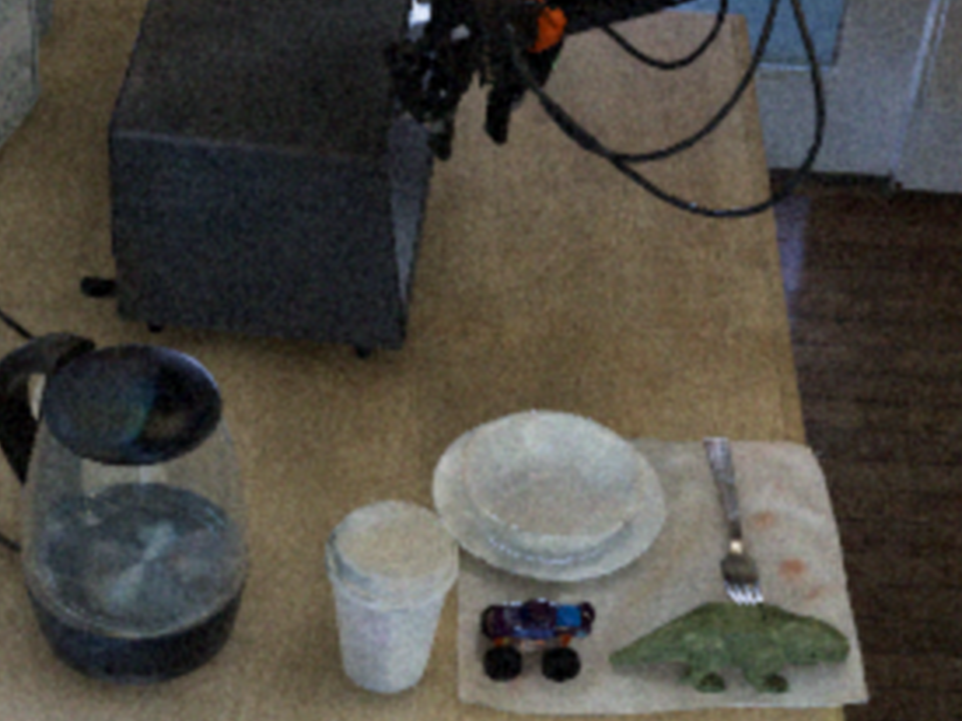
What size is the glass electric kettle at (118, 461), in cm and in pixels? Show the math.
True size: about 23.2 cm
Opposite edges: (91, 339), (165, 671)
Apparent size = sqrt((165 - 91)^2 + (671 - 339)^2) = 340 px
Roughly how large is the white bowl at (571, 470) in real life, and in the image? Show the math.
True size: about 13.5 cm
Opposite edges: (462, 481), (646, 481)
Apparent size = 646 - 462 = 184 px
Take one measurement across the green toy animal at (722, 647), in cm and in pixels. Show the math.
True size: about 16.0 cm
Opposite edges: (619, 647), (849, 647)
Apparent size = 849 - 619 = 230 px
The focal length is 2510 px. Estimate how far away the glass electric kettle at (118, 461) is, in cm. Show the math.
Depth = focal length * true size / apparent size = 2510 * 23.2 / 340 = 171.3 cm
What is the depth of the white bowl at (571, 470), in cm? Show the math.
Depth = focal length * true size / apparent size = 2510 * 13.5 / 184 = 184.2 cm
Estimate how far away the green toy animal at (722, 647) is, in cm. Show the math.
Depth = focal length * true size / apparent size = 2510 * 16.0 / 230 = 174.6 cm
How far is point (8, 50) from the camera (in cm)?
212.8
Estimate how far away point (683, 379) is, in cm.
199.3
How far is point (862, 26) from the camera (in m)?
3.538
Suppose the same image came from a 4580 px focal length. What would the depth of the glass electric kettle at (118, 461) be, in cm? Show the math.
Depth = focal length * true size / apparent size = 4580 * 23.2 / 340 = 312.5 cm
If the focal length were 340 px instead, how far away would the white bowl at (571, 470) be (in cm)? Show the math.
Depth = focal length * true size / apparent size = 340 * 13.5 / 184 = 24.9 cm
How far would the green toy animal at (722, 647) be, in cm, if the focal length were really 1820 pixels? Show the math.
Depth = focal length * true size / apparent size = 1820 * 16.0 / 230 = 126.6 cm
